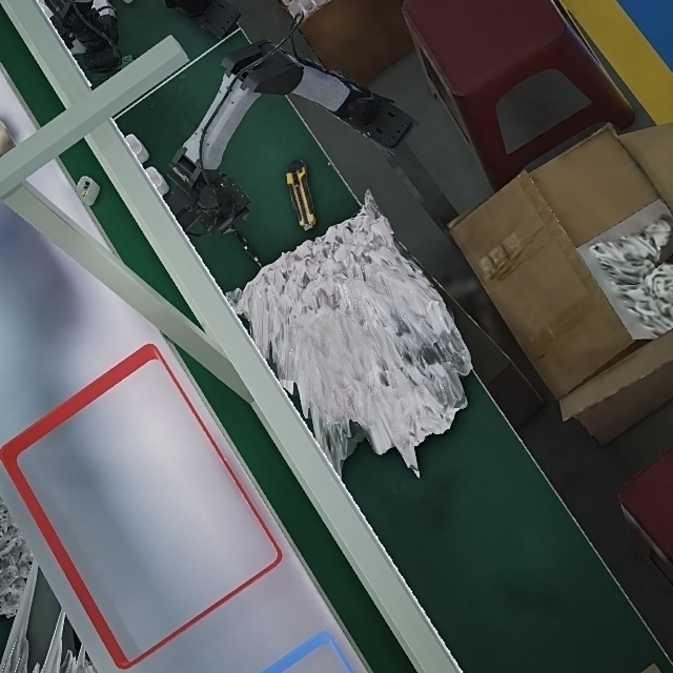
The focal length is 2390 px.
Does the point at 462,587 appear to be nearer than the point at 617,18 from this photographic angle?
Yes

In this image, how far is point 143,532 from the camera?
13.448ft

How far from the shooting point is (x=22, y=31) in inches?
197.89

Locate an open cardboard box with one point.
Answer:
(561,299)

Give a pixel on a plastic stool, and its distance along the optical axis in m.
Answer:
[475, 35], 5.031 m

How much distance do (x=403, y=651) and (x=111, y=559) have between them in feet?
1.98

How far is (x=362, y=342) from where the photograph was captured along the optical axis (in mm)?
4499

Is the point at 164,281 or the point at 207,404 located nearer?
the point at 207,404

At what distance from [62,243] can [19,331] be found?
553mm

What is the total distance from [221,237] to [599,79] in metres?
0.97

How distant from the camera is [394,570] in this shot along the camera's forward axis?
127.92 inches

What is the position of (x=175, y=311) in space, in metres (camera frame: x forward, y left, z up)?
(4.183, 0.282, 0.043)

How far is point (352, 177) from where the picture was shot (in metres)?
5.54

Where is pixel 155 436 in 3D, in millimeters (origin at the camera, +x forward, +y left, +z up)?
(4148, 314, -174)

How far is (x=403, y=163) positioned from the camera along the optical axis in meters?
4.90

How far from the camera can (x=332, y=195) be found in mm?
4689

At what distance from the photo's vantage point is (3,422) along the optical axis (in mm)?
4248

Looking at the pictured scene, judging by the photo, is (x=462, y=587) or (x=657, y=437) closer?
(x=462, y=587)

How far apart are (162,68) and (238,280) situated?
1.19 m
